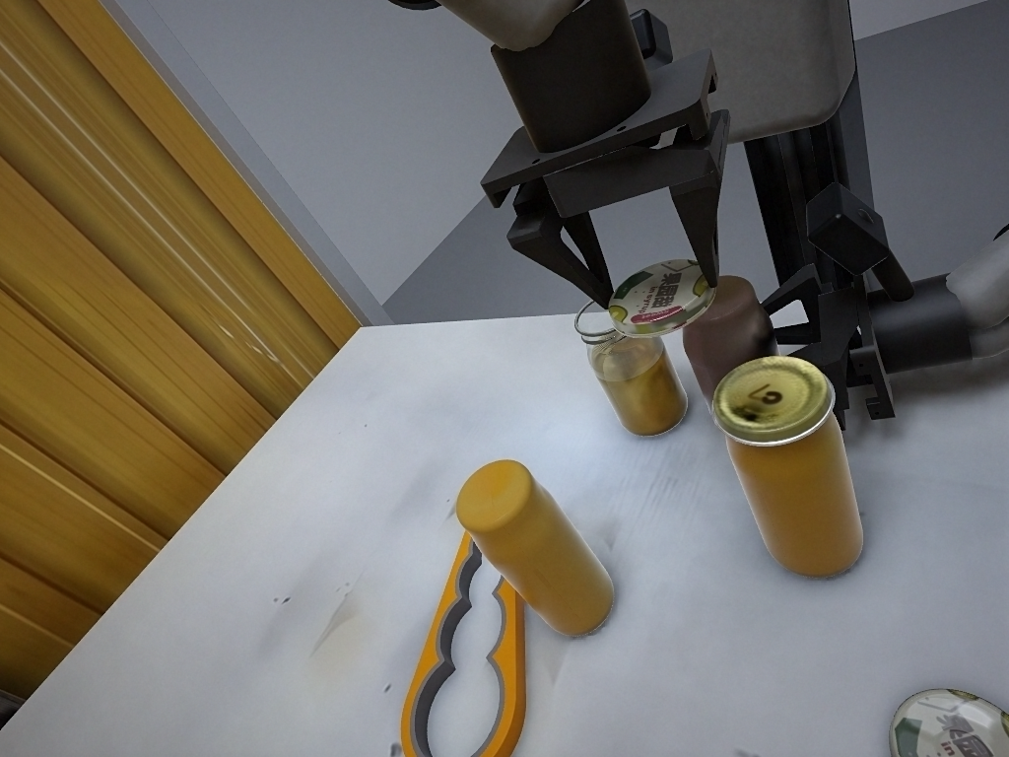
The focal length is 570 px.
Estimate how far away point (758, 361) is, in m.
0.308
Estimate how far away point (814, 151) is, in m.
0.618
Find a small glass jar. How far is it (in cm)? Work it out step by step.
Location: (634, 373)
Opposite edges: (598, 381), (665, 347)
Size in pixels = √((665 - 598)² + (381 - 347)²) = 75 px
Physical size ≈ 6.1 cm
Depth = focal length · physical size / size in pixels = 570 · 6.1 / 75 = 46.4 cm
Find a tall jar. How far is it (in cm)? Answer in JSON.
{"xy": [508, 516], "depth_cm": 32.3}
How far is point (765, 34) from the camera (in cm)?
46.2
